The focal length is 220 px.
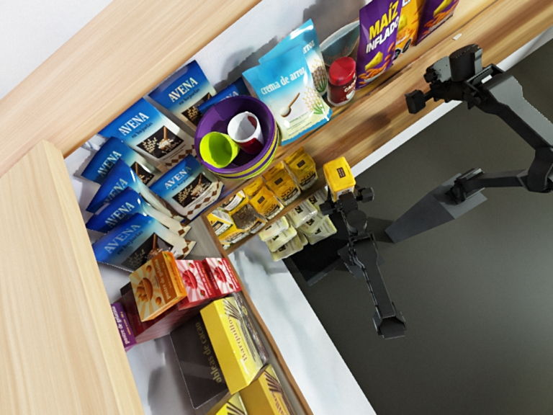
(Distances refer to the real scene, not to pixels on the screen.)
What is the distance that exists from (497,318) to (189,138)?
7.789 ft

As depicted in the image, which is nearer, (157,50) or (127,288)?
(157,50)

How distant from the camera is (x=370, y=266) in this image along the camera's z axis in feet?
2.225

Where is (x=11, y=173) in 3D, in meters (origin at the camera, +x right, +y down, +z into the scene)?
(-0.419, -0.053, 0.353)

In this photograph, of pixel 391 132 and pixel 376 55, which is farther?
pixel 391 132

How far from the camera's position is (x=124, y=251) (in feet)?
1.897

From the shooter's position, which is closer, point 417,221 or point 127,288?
point 127,288

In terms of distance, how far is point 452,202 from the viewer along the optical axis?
2.979 feet

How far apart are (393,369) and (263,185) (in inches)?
73.02

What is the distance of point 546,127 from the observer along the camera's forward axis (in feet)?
1.627

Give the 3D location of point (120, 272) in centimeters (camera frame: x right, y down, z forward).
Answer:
(-43.2, 18.1, 61.8)

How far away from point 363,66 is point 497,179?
52.1 cm

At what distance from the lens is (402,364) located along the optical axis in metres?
1.744

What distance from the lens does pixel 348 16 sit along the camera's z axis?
29.37 inches

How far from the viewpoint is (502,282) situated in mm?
1691

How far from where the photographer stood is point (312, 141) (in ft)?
3.769

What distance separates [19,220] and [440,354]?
2.387 m
